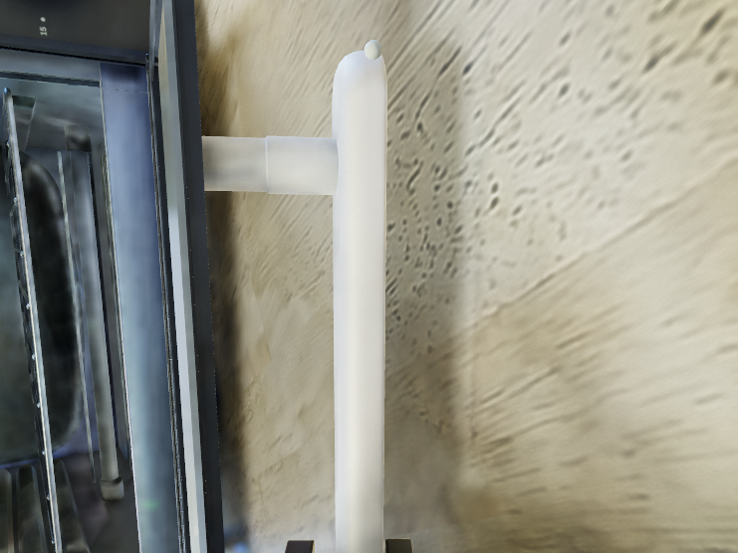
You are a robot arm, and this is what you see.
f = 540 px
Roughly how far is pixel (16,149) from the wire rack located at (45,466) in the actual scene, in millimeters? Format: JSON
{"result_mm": 171}

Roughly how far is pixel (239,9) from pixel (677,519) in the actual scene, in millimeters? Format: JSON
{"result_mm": 244}

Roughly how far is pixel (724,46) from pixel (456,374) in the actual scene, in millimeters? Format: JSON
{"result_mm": 84}

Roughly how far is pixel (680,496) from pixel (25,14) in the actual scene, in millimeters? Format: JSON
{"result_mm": 291}

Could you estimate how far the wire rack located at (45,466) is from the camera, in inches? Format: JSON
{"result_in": 11.5}

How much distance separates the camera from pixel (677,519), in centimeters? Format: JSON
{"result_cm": 9.0}

